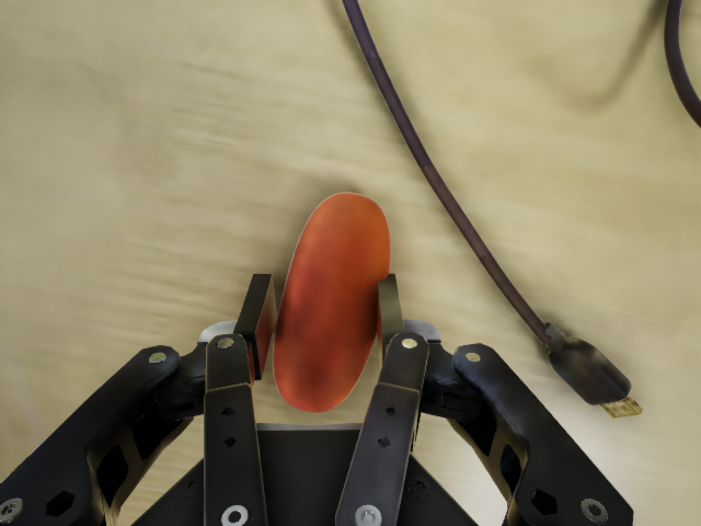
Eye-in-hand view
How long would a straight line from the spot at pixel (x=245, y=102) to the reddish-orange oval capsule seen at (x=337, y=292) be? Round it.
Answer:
About 0.09 m.
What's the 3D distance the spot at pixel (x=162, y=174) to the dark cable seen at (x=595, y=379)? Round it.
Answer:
~0.19 m
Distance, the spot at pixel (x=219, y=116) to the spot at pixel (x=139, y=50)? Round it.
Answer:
roughly 0.04 m
